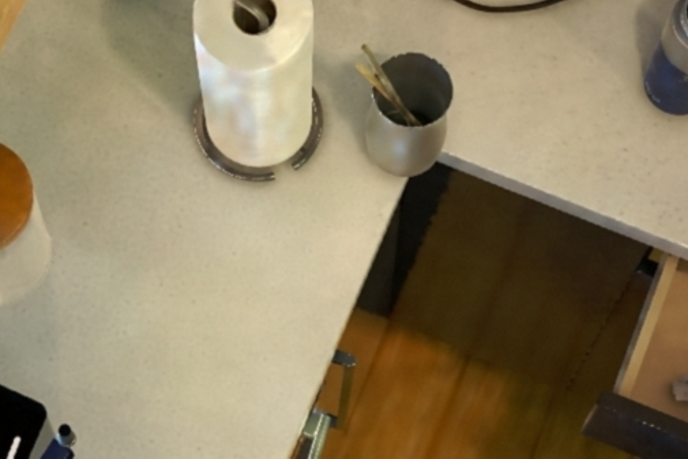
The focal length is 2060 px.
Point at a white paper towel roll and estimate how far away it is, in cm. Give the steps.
Location: (248, 96)
Endpoints: (197, 61), (311, 61)
Span in pixels = 311 − 197 = 114 px
Actual span ≈ 11.1 cm
Depth = focal length × actual span ÷ span in pixels = 2060 × 11.1 ÷ 114 = 200.6 cm
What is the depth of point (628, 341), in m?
2.601
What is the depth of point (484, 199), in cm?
235.1
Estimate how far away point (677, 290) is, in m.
2.330
